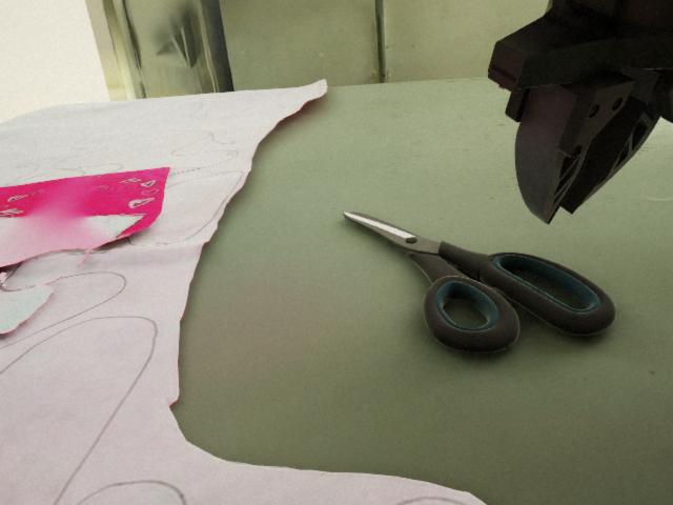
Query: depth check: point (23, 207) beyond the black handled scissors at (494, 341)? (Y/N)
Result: Y
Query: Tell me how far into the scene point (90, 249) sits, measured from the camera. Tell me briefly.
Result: The distance from the camera to point (90, 249) is 41.9 centimetres.
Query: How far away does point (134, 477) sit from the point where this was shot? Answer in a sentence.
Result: From the viewpoint of this photo, point (134, 477) is 23.0 centimetres away.
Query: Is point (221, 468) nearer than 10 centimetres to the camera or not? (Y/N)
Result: N
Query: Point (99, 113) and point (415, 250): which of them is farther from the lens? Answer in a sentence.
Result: Ranking point (99, 113) and point (415, 250) by depth, the farther comes out as point (99, 113).
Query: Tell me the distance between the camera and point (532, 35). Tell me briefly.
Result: The scene depth at point (532, 35) is 22.5 centimetres.
